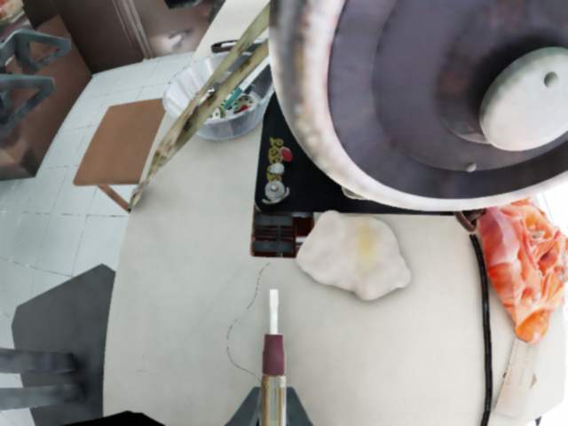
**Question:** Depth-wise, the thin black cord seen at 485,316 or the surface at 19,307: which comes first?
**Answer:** The thin black cord seen at 485,316

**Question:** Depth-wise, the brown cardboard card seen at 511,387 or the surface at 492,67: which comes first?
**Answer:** The surface at 492,67

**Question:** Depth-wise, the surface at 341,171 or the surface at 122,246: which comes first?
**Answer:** The surface at 341,171

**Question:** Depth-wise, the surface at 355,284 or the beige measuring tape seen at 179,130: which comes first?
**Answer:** The beige measuring tape seen at 179,130

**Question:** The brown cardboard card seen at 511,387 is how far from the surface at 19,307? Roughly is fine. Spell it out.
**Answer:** Forty-nine inches

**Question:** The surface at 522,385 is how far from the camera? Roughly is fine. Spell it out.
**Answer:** Five inches

